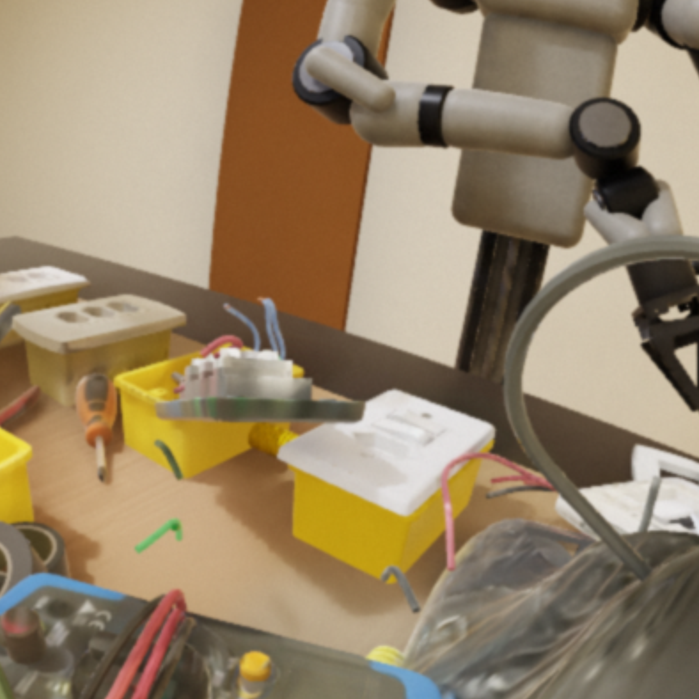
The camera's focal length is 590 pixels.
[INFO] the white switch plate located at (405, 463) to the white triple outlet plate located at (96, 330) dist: 242 millimetres.
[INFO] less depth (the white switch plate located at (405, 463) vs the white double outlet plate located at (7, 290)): The white switch plate.
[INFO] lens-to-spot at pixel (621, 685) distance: 100 millimetres.
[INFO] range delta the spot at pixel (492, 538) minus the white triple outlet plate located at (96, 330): -121 millimetres.
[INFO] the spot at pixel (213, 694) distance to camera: 130 millimetres.
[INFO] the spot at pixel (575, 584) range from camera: 151 millimetres.
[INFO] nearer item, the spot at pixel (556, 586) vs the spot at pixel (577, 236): The spot at pixel (556, 586).
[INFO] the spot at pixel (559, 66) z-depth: 627 millimetres.
